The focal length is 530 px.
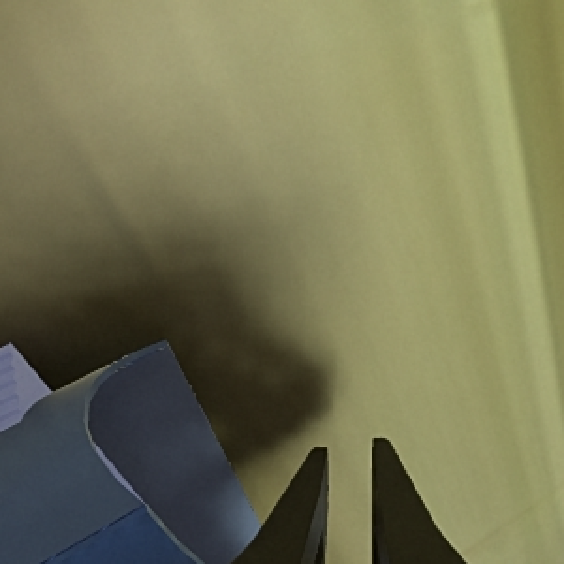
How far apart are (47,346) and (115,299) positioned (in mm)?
13

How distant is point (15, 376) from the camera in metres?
0.085

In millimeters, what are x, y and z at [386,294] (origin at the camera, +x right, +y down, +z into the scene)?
(25, 2, 120)

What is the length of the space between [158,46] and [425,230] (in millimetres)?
66

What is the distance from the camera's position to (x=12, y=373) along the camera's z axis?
0.280 ft

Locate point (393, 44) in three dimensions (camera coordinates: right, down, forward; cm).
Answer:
(2.2, -4.6, 9.6)

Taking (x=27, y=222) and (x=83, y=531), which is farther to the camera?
(x=27, y=222)

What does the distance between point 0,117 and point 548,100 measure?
0.109m

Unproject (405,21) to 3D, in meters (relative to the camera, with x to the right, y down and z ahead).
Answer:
(0.024, -0.050, 0.094)

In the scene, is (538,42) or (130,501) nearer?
(130,501)

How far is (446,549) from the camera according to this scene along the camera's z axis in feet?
0.221

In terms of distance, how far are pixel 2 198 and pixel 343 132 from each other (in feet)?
0.190

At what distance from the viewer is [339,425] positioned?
131 mm

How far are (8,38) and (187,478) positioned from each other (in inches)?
3.46

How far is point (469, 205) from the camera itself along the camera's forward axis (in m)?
0.118

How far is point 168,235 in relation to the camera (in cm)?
9.7

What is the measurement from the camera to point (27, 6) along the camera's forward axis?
7.6cm

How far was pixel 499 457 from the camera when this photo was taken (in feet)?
0.534

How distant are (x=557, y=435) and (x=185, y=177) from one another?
0.496 ft

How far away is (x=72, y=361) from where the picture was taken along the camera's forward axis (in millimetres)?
101
